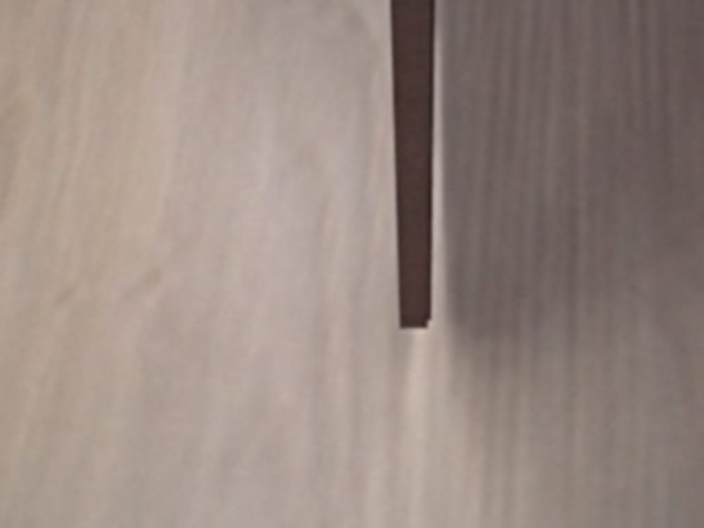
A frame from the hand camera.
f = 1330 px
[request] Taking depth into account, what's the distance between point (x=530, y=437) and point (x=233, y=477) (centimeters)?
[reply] 4
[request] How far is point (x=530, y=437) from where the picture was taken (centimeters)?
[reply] 19
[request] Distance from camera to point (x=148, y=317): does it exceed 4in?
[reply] yep
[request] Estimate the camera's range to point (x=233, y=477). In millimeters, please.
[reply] 194
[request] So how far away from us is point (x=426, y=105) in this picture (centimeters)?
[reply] 13
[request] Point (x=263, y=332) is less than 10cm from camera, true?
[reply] nope
